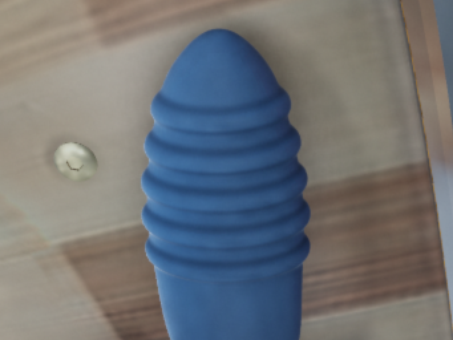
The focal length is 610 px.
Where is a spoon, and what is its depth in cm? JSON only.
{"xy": [243, 332], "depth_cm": 8.9}
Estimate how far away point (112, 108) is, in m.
0.086
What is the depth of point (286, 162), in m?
0.080
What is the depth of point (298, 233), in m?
0.084
